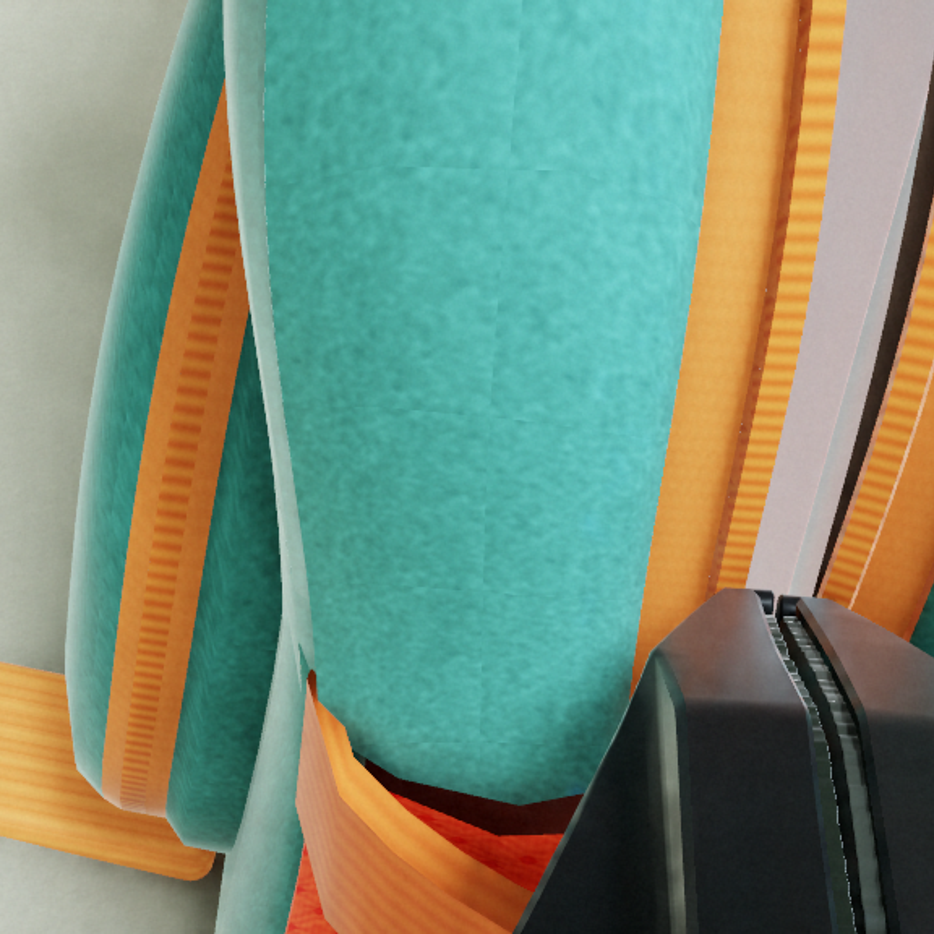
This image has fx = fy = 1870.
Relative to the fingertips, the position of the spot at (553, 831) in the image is lower.
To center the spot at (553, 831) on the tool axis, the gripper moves 0.017 meters left and 0.027 meters down.
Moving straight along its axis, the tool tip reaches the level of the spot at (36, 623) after 0.092 meters.
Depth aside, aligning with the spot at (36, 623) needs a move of 0.090 meters left and 0.067 meters down.
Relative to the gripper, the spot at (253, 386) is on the left.
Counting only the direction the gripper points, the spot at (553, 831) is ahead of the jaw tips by 0.008 meters.
